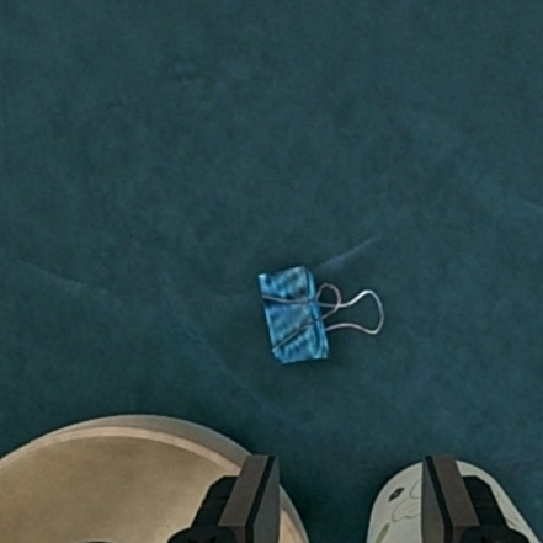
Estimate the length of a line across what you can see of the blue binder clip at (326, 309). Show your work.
Physical span ≈ 4.0 cm
Edge pixels: (267, 321), (380, 299)
Apparent span = √((380 - 267)² + (321 - 299)²) = 115 px
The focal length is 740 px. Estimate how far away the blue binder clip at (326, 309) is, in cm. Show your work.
Distance from the camera = focal length × physical span / apparent span = 740 × 4.0 / 115 = 25.7 cm
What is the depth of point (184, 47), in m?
0.238
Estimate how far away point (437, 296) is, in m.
0.258
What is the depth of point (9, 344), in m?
0.262
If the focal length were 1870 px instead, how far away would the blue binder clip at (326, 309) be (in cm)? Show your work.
Distance from the camera = focal length × physical span / apparent span = 1870 × 4.0 / 115 = 65.0 cm
